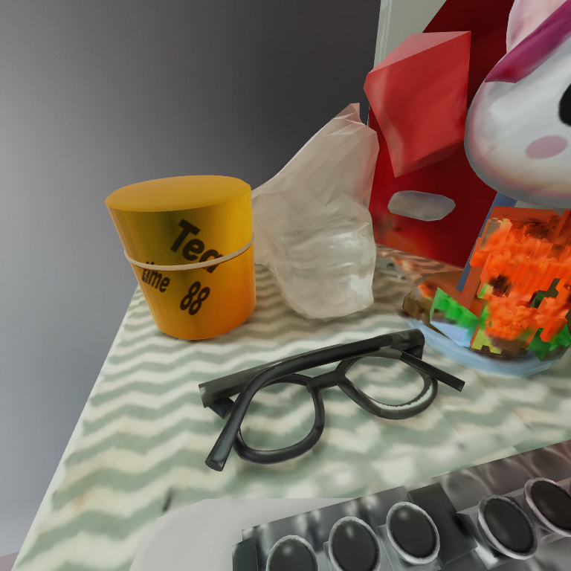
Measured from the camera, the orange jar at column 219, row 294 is 0.203 metres away.
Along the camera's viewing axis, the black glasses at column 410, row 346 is 0.182 metres out.
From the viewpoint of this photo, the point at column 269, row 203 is 0.295 metres away.
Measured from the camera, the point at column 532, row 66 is 0.108 metres away.
